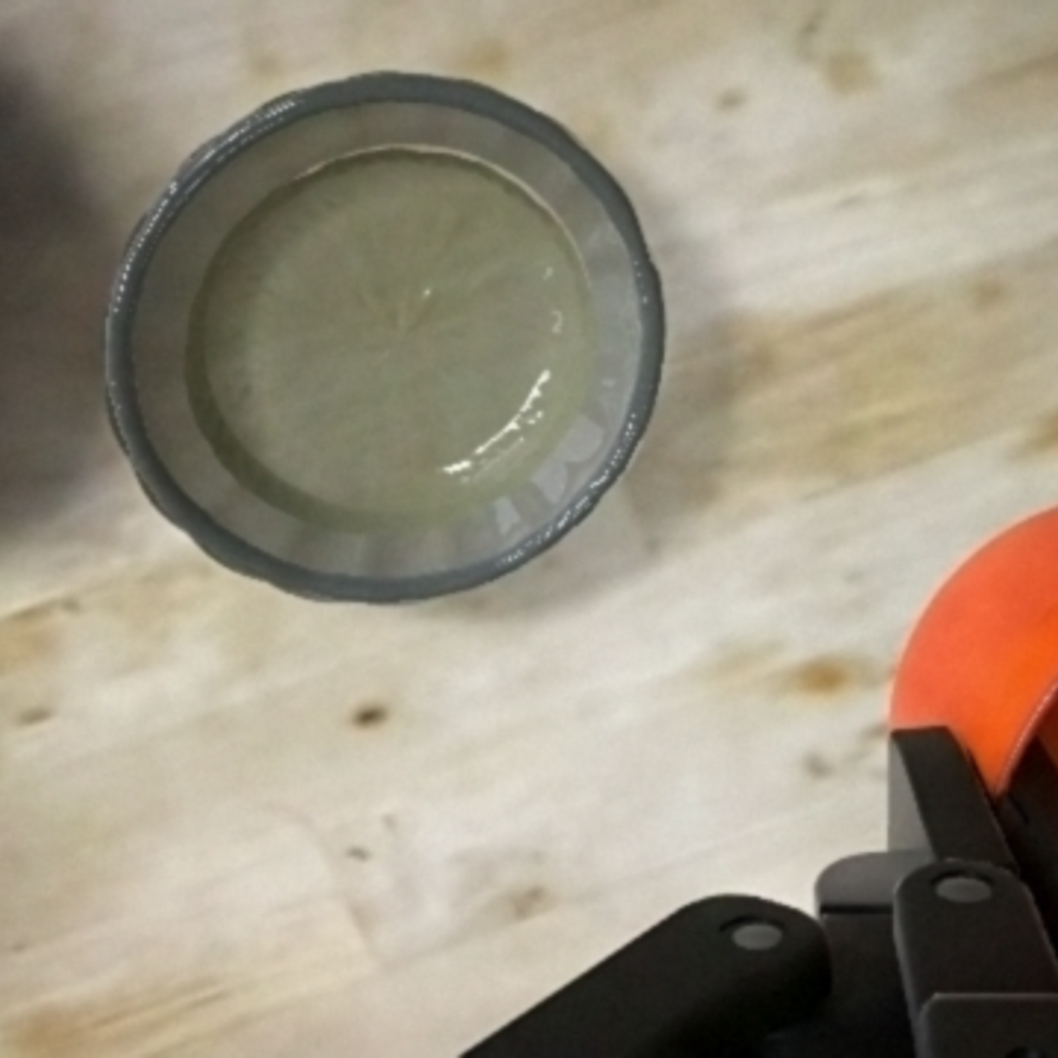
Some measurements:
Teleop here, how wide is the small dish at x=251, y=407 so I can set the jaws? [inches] 3.8 in.
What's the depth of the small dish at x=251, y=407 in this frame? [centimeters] 26.5 cm.
